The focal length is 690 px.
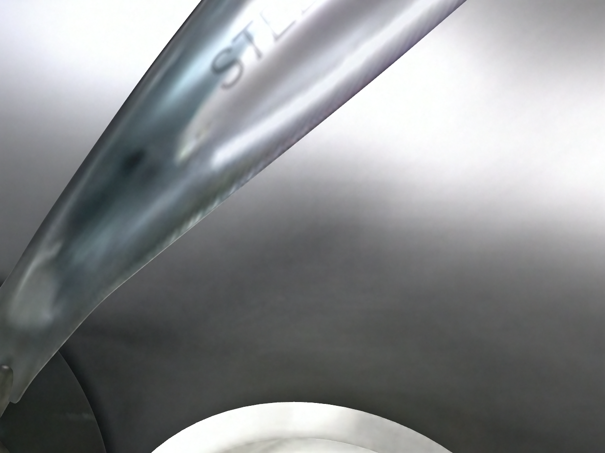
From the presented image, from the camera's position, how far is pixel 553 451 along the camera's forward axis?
20.1cm

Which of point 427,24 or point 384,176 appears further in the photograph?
point 384,176

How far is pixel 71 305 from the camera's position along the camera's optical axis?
13.0cm

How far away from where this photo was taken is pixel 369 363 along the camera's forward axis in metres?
0.205

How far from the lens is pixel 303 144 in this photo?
20.1cm

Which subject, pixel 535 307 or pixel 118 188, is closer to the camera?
pixel 118 188

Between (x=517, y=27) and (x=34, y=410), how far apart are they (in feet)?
0.546

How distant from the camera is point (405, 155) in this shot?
19.8 centimetres

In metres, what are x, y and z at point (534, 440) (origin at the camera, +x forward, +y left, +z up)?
(0.201, -0.068, -0.063)

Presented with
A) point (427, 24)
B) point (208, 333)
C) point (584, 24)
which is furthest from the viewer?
point (208, 333)

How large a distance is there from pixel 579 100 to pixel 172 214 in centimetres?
12.9

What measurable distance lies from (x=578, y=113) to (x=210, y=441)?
0.132 m

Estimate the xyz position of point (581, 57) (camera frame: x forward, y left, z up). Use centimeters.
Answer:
(19.0, -7.7, 4.7)

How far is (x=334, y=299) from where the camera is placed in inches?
8.04

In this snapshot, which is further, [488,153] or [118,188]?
[488,153]

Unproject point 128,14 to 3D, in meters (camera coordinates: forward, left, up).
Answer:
(0.204, 0.051, 0.063)

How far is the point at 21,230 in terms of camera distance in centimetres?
21.4

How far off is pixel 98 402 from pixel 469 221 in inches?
4.99

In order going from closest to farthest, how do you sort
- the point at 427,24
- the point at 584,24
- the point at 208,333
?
the point at 427,24 → the point at 584,24 → the point at 208,333

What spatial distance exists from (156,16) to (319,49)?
11.8cm

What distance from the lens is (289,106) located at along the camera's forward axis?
104 mm

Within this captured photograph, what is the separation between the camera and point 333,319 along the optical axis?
0.672 feet

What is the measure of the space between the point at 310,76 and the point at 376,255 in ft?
0.349
